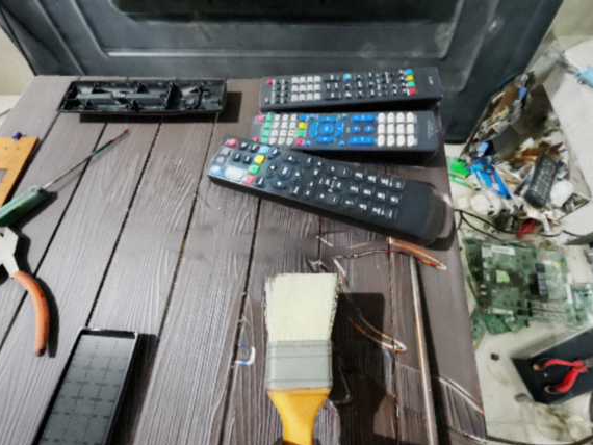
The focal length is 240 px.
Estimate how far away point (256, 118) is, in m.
0.241
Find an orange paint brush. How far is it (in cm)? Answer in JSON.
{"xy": [303, 384], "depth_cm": 13.0}
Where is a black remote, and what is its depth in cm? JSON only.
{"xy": [306, 174], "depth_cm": 20.4}
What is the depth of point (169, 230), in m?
0.207
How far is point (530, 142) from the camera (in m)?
0.657
